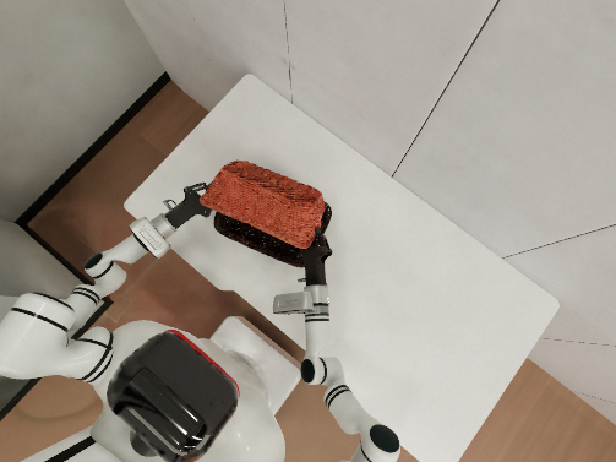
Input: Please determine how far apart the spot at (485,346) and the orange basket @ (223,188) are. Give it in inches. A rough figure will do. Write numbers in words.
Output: Thirty-three inches
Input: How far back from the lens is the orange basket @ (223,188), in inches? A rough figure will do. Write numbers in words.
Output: Thirty-four inches
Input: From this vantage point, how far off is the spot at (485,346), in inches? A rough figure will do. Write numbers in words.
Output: Forty-two inches
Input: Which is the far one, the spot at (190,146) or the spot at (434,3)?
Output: The spot at (190,146)
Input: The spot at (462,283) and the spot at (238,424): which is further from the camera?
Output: The spot at (462,283)
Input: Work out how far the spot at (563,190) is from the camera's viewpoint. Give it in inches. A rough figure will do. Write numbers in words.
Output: Twenty-nine inches
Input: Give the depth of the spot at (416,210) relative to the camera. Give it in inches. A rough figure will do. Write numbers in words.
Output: Forty-five inches
